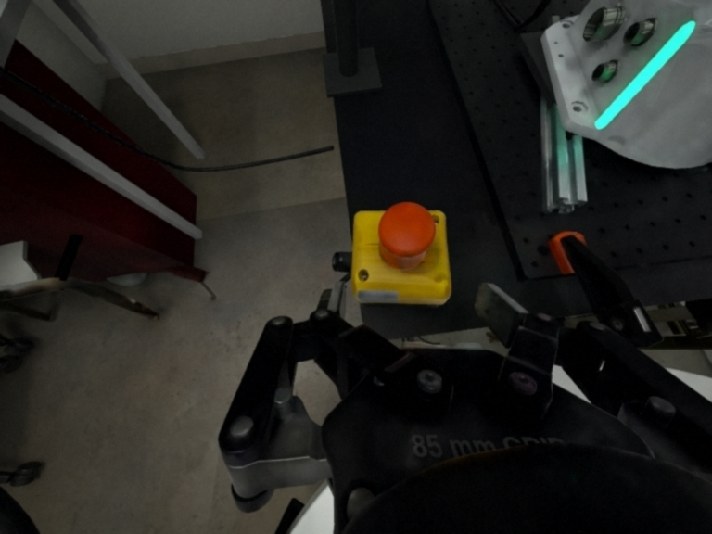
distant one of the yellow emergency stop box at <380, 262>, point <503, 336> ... yellow emergency stop box at <380, 262>
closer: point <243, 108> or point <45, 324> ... point <45, 324>
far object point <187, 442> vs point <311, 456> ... point <187, 442>
